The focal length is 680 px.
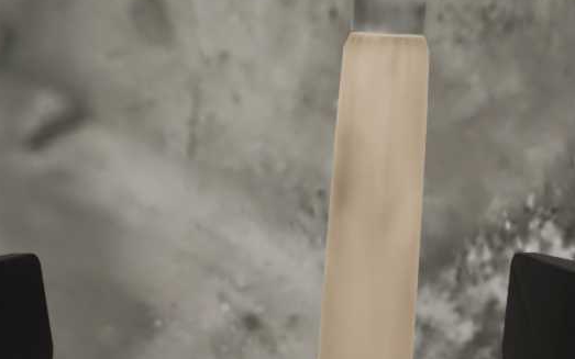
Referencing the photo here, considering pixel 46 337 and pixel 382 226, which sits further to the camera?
pixel 382 226

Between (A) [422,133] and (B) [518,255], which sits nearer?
(B) [518,255]

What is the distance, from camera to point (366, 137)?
19.6cm

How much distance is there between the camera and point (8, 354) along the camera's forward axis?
0.071 meters

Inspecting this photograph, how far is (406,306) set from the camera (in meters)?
0.213

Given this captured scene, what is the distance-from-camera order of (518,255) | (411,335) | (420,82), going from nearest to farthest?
(518,255) → (420,82) → (411,335)

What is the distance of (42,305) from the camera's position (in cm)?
7.9

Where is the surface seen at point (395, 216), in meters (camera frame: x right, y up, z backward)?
(0.032, -0.011, -0.202)

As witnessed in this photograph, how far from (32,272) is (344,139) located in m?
0.135

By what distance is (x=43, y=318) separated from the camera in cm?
7.9

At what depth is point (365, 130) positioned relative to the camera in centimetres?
19.6

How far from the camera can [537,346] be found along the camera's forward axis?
0.067 meters

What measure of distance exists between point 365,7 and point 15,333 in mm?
143

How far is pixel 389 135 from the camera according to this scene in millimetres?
195

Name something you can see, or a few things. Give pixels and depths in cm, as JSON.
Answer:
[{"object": "hand trowel", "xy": [391, 115], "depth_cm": 19.4}]

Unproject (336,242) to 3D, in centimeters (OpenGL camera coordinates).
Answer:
(1.5, -1.9, -21.0)

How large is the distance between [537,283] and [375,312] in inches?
5.72
